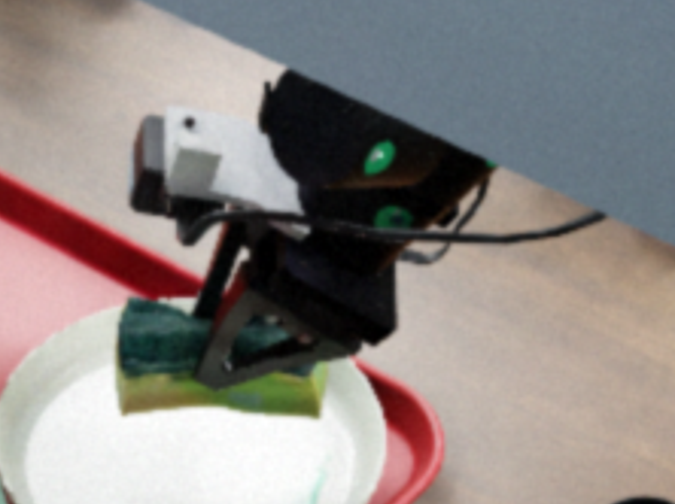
What's the camera's distance to the spot at (x=129, y=217)?
(1) 1.4 metres
(2) 1.0 metres
(3) 2.1 metres
(4) 3.0 metres
Answer: (4) 3.0 metres
Is the spot at (x=80, y=308) less than 7 metres out from the lens?
(1) Yes
(2) No
Answer: (1) Yes
Kindly provide the distance between the spot at (x=168, y=368) and the spot at (x=101, y=335).
Answer: 0.1 metres
The spot at (x=168, y=368) is how far from the camera?
(1) 9.4 metres
(2) 5.2 metres
(3) 2.8 metres
Answer: (3) 2.8 metres
What's the camera depth reading for the spot at (x=305, y=174)?
(1) 5.7 metres
(2) 12.0 metres
(3) 2.7 metres
Answer: (3) 2.7 metres
